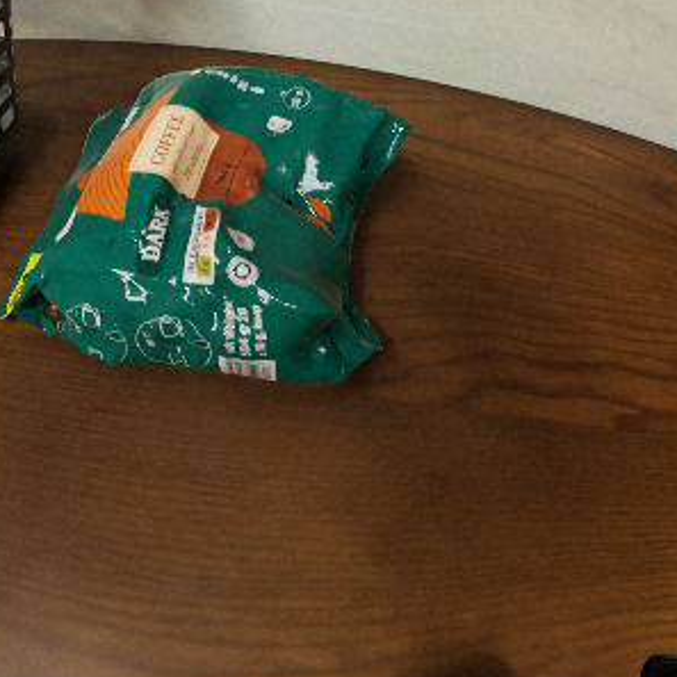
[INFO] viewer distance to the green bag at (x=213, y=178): 13 inches.
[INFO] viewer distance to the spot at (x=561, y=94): 21 inches.
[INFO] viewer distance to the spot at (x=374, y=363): 14 inches.
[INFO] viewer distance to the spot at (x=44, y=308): 12 inches.
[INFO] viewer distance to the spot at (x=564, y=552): 12 inches.
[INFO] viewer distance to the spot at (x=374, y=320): 14 inches.
